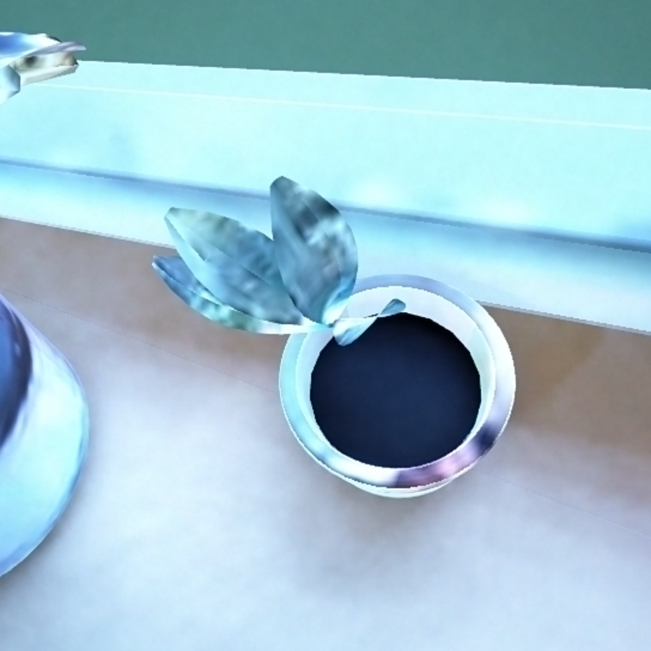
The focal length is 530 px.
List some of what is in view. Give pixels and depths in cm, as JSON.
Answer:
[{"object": "potted plant", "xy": [382, 382], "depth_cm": 11.3}]

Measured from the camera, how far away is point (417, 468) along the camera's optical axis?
0.096 metres

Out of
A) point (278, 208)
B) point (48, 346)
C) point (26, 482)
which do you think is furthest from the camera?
point (48, 346)

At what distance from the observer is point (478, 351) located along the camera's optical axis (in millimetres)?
109

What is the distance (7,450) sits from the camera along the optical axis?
0.346ft

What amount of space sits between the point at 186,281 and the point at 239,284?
1.7 centimetres

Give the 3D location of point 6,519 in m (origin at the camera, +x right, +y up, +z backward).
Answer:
(-0.071, -0.043, -0.112)

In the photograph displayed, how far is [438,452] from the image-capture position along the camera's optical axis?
0.105 metres

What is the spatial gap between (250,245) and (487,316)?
0.157 feet

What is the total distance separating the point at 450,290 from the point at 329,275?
0.031 m

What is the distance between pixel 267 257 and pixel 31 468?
7.5 centimetres

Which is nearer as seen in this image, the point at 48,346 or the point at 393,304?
the point at 393,304

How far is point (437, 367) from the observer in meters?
0.112

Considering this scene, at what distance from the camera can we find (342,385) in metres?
0.113

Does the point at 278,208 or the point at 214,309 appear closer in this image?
the point at 278,208

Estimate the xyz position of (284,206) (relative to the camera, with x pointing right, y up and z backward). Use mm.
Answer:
(-6, 16, -73)

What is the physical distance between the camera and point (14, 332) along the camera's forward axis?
0.115m

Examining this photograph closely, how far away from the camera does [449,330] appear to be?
0.379 feet
